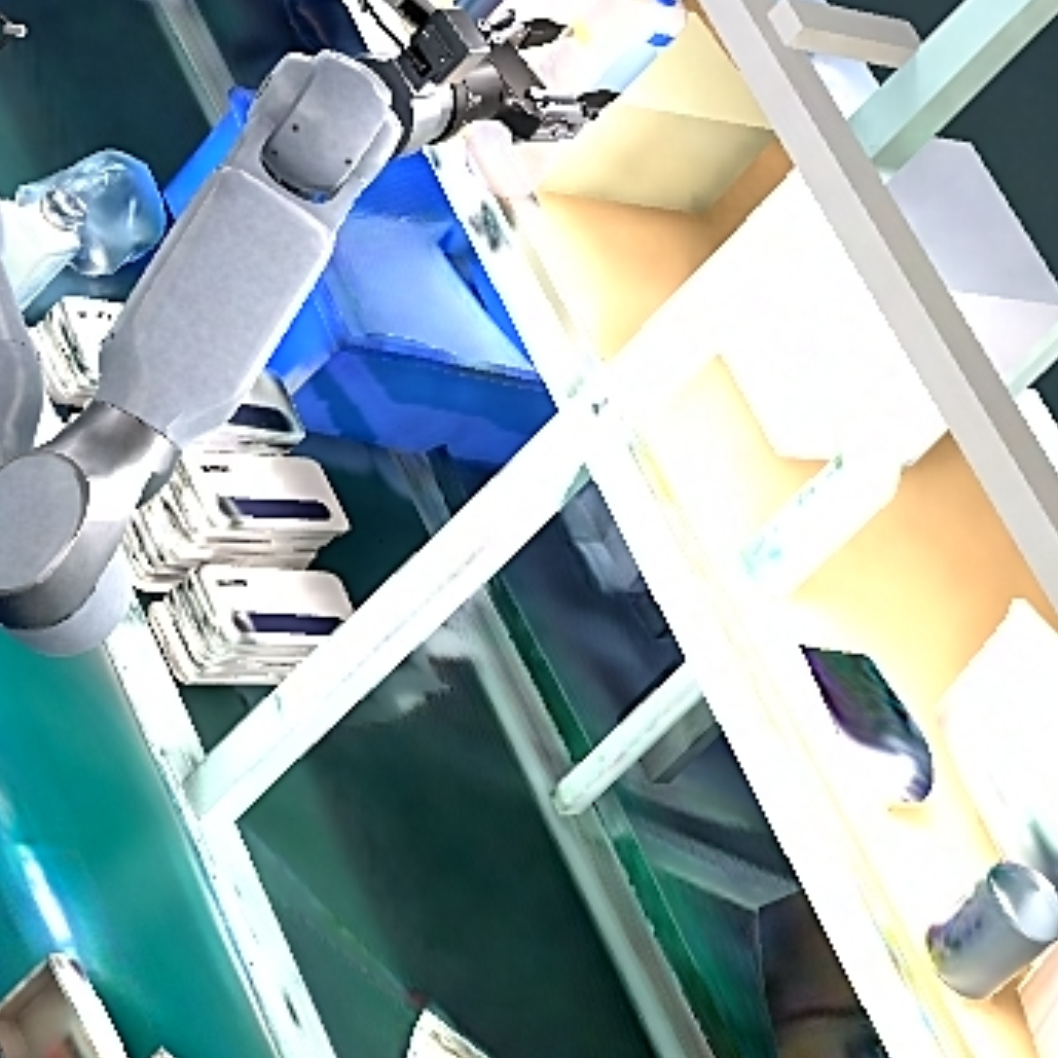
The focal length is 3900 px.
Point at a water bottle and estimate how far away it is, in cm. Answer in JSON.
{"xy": [646, 23], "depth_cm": 283.6}
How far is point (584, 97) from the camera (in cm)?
284.7
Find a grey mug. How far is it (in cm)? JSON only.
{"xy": [988, 957], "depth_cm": 263.4}
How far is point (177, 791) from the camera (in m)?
3.114
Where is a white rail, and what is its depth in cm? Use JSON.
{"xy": [285, 976], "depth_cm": 304.7}
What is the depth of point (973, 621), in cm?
300.6
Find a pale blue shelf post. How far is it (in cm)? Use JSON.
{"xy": [522, 498], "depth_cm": 294.0}
